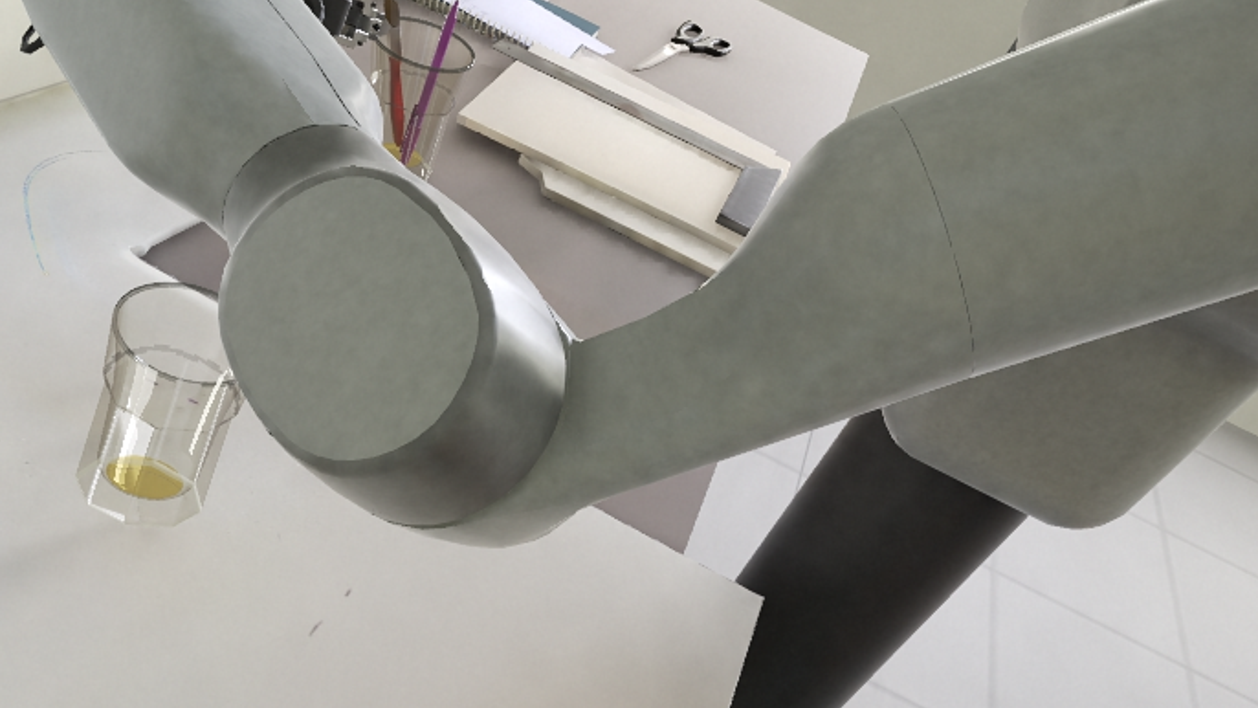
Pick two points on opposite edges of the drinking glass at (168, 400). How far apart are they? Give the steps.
Physical span ≈ 14.0 cm
Endpoints: (139, 526), (195, 284)
Span in the image = √((195 − 139)² + (526 − 284)²) = 248 px
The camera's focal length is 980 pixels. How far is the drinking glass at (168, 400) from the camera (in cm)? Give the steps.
Distance = focal length × physical span / span in the image = 980 × 14.0 / 248 = 55.3 cm
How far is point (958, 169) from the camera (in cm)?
26.0
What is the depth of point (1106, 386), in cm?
48.1
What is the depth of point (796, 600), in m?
0.70
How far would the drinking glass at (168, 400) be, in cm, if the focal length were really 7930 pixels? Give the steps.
Distance = focal length × physical span / span in the image = 7930 × 14.0 / 248 = 447.7 cm
